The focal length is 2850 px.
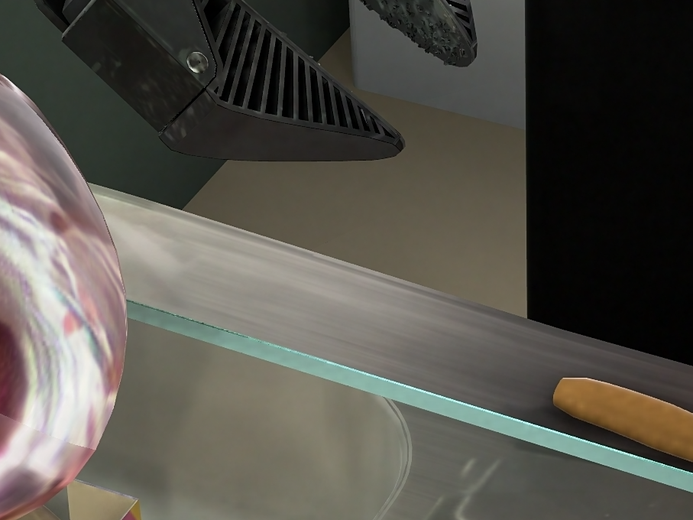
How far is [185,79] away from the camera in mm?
636

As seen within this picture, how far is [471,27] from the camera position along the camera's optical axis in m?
0.68

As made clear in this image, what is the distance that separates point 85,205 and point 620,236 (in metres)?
1.03

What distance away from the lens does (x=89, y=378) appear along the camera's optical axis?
0.50m

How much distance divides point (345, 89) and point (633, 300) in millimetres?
923

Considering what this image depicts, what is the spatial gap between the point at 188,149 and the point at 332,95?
3.6 centimetres

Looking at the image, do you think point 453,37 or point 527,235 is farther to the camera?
point 527,235

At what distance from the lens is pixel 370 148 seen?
0.66 m

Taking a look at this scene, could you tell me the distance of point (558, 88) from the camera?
148.7cm

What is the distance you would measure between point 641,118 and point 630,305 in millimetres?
123

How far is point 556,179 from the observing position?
4.991 ft

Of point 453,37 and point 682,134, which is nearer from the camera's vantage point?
point 453,37

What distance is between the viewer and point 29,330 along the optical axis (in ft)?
1.60

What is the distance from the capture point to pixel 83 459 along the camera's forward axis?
0.50m

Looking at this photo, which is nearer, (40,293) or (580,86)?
(40,293)

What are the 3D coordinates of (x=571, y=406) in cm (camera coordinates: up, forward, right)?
(-6.1, 117.8, 9.3)

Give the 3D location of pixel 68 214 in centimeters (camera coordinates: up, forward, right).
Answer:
(0.8, 51.5, -5.0)

